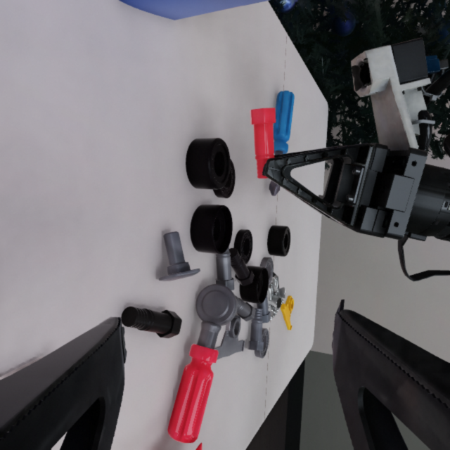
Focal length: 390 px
camera range to the black tire at column 211, row 162 - 32.3 centimeters.
TCP centering move for the red handled grey ratchet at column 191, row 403 - Left by 2.9 centimeters, down by 20.1 centimeters.
the red handled grey ratchet distance from lens - 32.3 centimeters.
required vertical gripper shift to the surface at column 370, row 65, wrist frame - Up by 5.9 centimeters.
the black bolt at column 136, row 318 fingertip range - 17.5 centimeters.
fingertip-to-surface at column 182, row 420 lateral offset - Left by 3.7 centimeters.
the black tire at column 211, row 162 L/R of the fingertips - Left.
